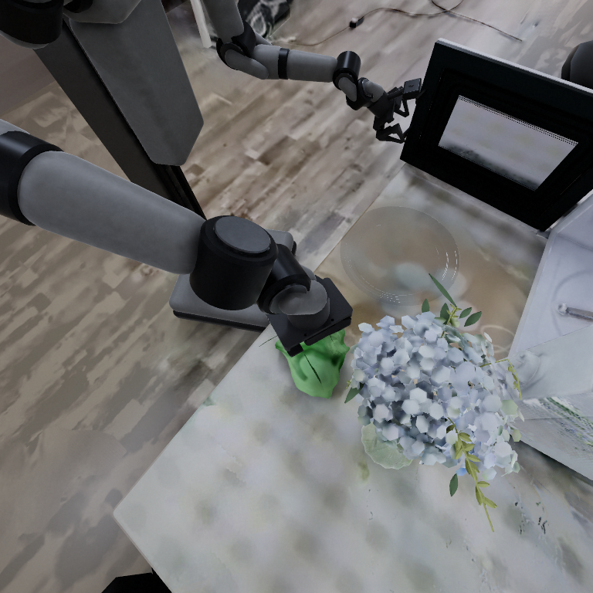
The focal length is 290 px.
the camera and point (56, 305) less than 300 centimeters apart?
Answer:
Yes
the camera and the pale blue artificial flowers at (411, 411) less than 30 centimeters apart?
Answer:
Yes
the camera and the clear glass turntable plate at (372, 245) less than 100 centimeters apart?
Answer:
Yes
the camera and point (381, 540) less than 20 centimeters apart?
Answer:
No
the camera and point (17, 528) less than 60 centimeters apart?
Answer:
No
the camera and point (234, 378) less than 40 centimeters apart?
Answer:
No
